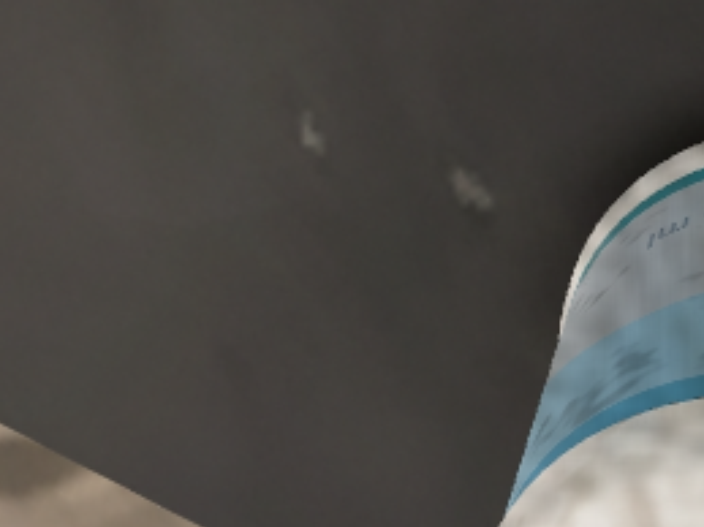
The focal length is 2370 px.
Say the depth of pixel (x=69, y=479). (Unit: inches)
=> Roughly 14.2 inches
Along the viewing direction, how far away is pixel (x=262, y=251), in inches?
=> Roughly 11.5 inches
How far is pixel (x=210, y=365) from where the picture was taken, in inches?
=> Roughly 11.8 inches
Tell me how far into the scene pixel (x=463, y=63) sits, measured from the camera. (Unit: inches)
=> Roughly 10.8 inches
